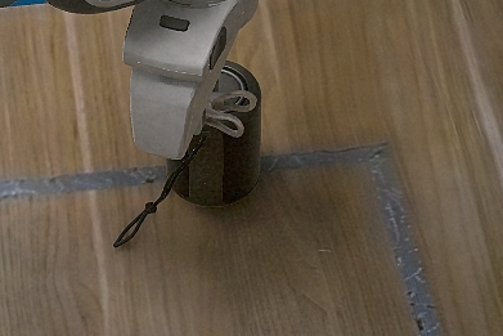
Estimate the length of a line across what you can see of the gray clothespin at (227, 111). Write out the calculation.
True size ~ 3.4 cm
Edge pixels: (219, 130), (237, 90)
Size in pixels = sqrt((237 - 219)**2 + (130 - 90)**2) = 44 px
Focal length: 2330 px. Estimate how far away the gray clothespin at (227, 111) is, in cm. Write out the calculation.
Depth = focal length * true size / size in pixels = 2330 * 3.4 / 44 = 180.0 cm
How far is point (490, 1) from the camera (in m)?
2.095
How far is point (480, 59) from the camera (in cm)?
204.6
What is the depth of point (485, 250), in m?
1.897
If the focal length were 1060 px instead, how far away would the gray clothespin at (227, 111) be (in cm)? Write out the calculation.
Depth = focal length * true size / size in pixels = 1060 * 3.4 / 44 = 81.9 cm
